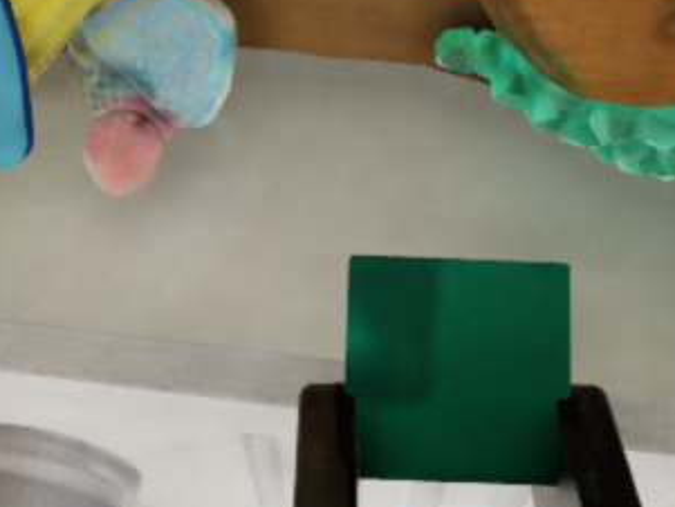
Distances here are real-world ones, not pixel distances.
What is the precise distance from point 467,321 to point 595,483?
0.084ft

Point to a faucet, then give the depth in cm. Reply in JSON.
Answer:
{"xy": [37, 501], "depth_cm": 18.8}

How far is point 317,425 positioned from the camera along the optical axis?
107 millimetres

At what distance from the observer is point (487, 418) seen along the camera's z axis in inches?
4.32

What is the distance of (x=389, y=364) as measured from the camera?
0.11 metres

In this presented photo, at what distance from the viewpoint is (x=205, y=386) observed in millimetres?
170

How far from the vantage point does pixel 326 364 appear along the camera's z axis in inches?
6.79

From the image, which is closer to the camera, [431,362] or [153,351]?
[431,362]

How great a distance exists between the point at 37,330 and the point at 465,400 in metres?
0.10

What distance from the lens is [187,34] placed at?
0.18m

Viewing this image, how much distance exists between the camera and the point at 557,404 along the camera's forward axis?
0.359 feet

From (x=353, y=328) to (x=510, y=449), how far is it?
0.03 meters

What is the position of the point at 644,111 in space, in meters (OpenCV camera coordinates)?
(0.062, -0.029, 0.177)

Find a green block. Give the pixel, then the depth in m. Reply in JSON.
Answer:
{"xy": [463, 353], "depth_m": 0.111}

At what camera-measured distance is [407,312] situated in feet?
0.37

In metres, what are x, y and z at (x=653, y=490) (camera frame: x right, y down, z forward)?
(0.065, 0.049, 0.176)

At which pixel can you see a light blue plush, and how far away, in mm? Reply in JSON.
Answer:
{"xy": [153, 66], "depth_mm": 183}
